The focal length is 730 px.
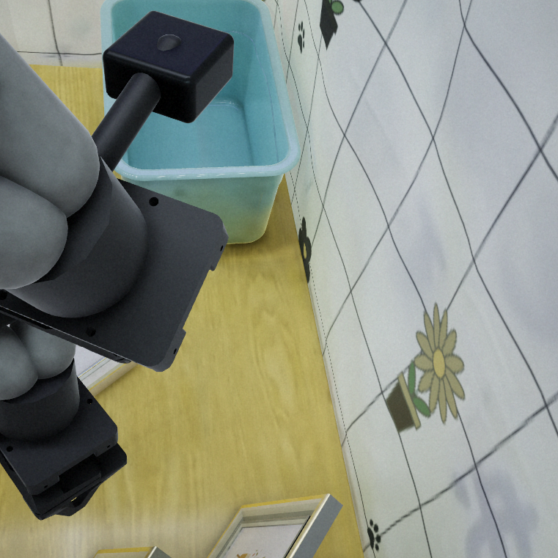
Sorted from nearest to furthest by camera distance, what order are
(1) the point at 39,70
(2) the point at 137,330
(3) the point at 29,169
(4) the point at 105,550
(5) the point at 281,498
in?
(3) the point at 29,169, (2) the point at 137,330, (4) the point at 105,550, (5) the point at 281,498, (1) the point at 39,70

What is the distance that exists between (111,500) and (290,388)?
0.780 feet

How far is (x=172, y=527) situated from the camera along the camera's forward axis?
768mm

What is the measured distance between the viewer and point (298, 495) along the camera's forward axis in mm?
803

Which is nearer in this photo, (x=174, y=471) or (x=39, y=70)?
(x=174, y=471)

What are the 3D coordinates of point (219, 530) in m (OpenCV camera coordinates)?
(-0.063, 0.265, 0.773)

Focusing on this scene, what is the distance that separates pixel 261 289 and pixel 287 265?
0.174 feet

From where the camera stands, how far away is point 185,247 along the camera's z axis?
0.937 feet

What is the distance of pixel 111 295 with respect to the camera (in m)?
0.274

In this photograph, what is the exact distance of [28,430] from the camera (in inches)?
17.71

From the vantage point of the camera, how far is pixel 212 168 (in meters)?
0.808

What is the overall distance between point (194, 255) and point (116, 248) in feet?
0.124

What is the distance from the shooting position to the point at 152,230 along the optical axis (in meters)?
0.289

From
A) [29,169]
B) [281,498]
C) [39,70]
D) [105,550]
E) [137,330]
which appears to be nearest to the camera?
[29,169]

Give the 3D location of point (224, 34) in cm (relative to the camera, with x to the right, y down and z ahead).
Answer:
(-2.3, -10.3, 30.8)

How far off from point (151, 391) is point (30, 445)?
38.8 centimetres

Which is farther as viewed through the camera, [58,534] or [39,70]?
[39,70]

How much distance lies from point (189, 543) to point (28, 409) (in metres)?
0.388

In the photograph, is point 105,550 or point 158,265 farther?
point 105,550

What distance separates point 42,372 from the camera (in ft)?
1.417

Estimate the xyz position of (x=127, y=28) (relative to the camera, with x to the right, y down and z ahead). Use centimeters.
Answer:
(-20.3, -33.4, 97.7)

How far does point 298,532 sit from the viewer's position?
0.619 m

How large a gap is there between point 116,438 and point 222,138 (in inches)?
26.17
